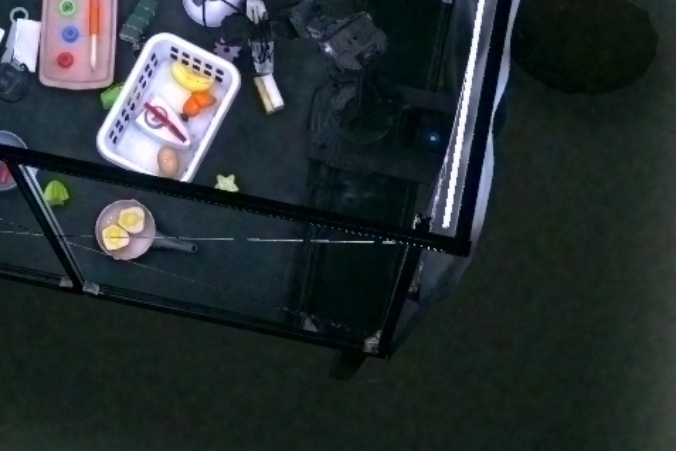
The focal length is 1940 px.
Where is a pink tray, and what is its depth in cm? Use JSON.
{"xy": [108, 17], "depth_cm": 393.1}
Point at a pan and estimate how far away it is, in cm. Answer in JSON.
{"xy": [109, 210], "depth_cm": 381.8}
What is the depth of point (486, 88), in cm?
257.3
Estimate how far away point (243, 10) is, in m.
3.848
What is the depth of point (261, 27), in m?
3.762
